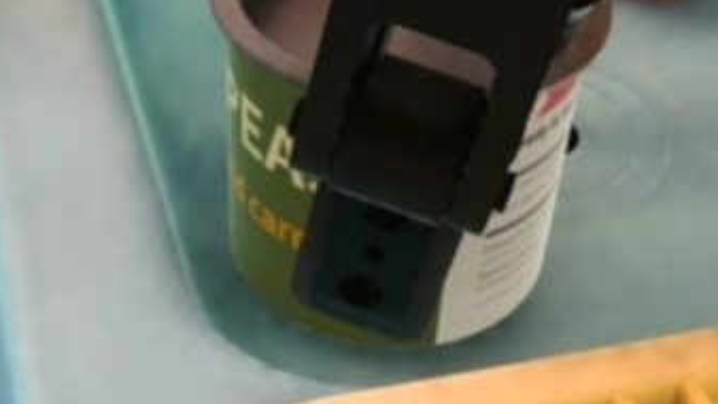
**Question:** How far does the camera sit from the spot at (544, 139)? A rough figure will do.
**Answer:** Approximately 21 centimetres.

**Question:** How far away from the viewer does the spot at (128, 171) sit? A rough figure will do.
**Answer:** Its depth is about 18 centimetres.

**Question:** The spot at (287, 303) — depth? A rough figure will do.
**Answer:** Roughly 23 centimetres.

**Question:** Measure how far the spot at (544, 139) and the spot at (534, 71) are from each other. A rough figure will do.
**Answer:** Close to 8 centimetres.

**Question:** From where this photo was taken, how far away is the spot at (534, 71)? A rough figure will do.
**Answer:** Roughly 14 centimetres.

